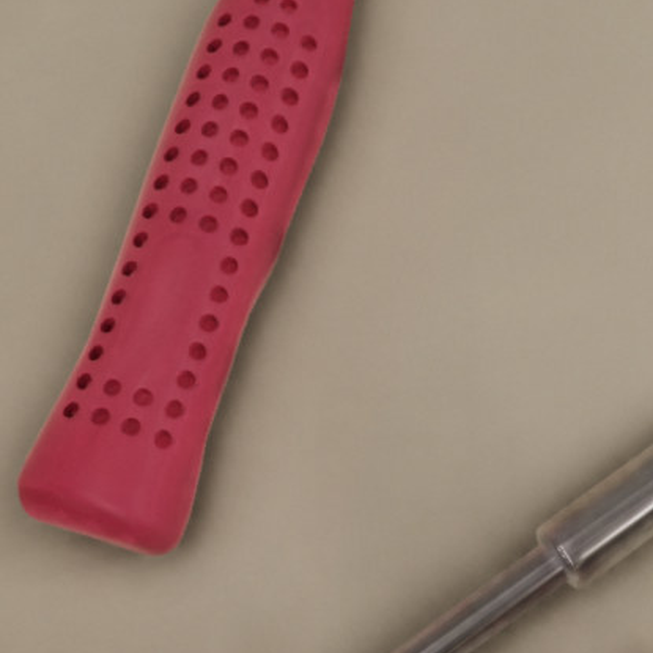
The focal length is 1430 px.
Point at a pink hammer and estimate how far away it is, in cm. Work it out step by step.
Pixel: (170, 293)
Endpoints: (138, 199), (281, 249)
Size in the image = √((281 - 138)² + (249 - 199)²) = 151 px
True size ≈ 2.2 cm
Depth = focal length × true size / size in the image = 1430 × 2.2 / 151 = 20.8 cm
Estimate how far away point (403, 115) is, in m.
0.222
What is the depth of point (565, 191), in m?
0.216
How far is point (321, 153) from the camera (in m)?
0.222
